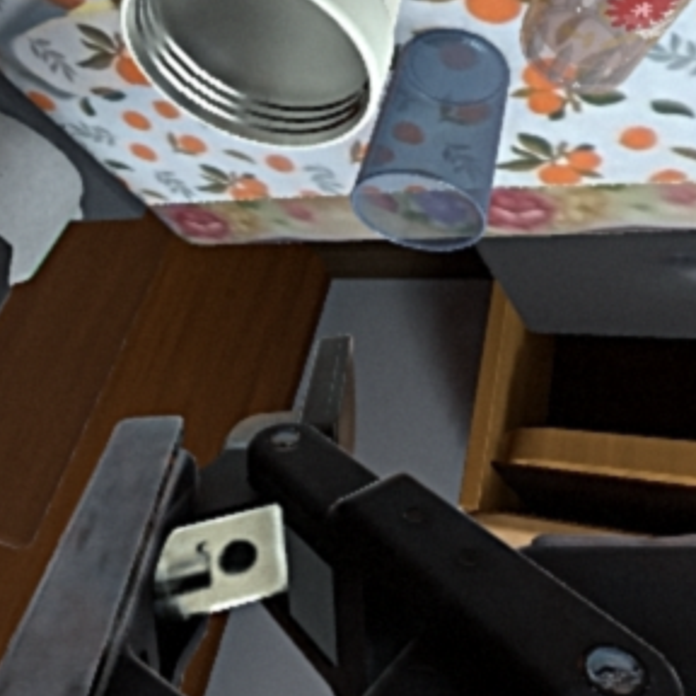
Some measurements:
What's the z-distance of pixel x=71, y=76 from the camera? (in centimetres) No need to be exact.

49 cm

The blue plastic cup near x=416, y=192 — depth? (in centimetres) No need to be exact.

40 cm

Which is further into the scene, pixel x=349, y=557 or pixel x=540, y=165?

pixel x=540, y=165

